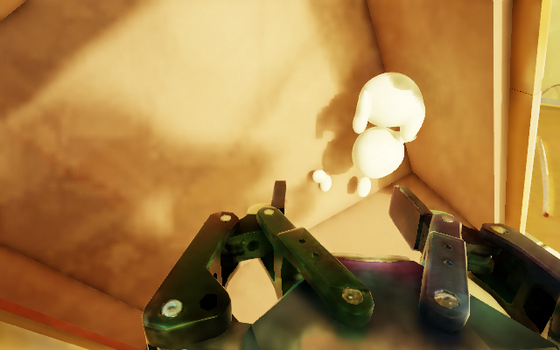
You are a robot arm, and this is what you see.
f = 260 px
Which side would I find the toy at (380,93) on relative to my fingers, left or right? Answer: Right
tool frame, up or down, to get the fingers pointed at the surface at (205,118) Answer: Up
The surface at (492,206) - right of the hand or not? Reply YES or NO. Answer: YES
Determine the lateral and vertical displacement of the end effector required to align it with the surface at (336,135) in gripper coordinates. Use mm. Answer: 15 mm right, 13 mm up
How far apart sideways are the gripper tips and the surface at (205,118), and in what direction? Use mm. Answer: 105 mm left
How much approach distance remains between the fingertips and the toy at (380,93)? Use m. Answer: 0.034 m
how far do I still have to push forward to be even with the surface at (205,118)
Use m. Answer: 0.070 m
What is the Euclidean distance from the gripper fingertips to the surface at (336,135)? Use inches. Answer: 4.3 in
